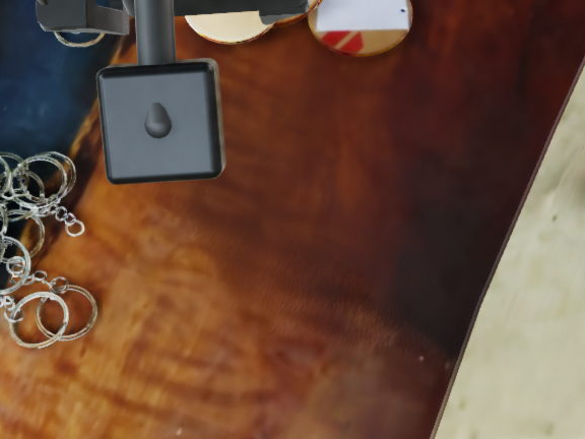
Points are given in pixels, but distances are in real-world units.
The segment joining pixel [282, 202] and pixel [447, 335] has a length of 9.7 cm.
In camera coordinates, pixel [198, 359] has a depth of 59.3 cm.
From the lens, pixel [282, 202] is about 63.2 cm away.
The distance from the camera to pixel [105, 215] is 63.0 cm.
Measured from the camera, pixel [427, 68] is 67.0 cm away.
Pixel [447, 335] appears at a camera distance of 59.7 cm.
The image puts pixel [536, 135] at a depth of 64.9 cm.
